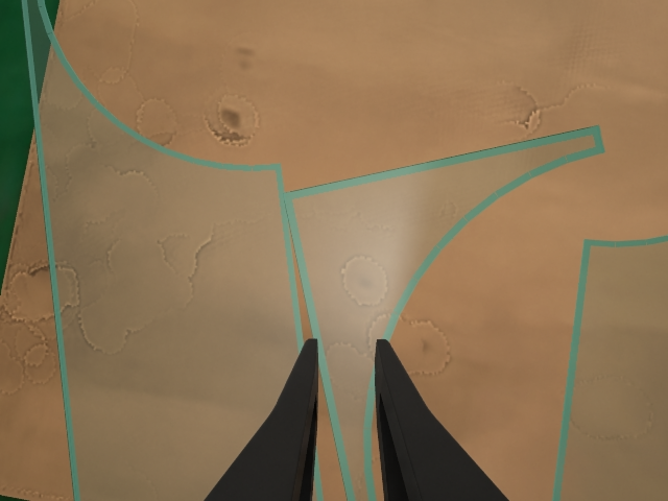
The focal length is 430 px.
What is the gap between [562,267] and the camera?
0.173 m

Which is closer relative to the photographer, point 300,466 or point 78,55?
point 300,466

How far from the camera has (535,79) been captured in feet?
0.576

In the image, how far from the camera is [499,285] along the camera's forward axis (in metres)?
0.173

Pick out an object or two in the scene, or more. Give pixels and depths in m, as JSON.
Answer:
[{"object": "clear glass offcut", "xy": [394, 225], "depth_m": 0.132}]

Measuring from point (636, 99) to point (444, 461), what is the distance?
6.77 inches

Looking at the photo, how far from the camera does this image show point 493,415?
0.172 meters

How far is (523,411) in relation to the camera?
17.2 cm

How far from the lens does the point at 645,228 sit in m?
0.173

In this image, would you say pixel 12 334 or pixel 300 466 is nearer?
pixel 300 466

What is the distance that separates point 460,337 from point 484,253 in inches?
1.40

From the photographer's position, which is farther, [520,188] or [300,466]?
[520,188]

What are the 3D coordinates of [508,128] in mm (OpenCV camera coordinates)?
(71, -50, 175)

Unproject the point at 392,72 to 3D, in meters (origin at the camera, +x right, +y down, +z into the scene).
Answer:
(0.024, -0.073, 0.177)

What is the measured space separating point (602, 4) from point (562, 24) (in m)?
0.018

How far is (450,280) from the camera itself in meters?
0.174

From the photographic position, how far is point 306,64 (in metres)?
0.178

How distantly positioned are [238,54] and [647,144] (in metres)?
0.171
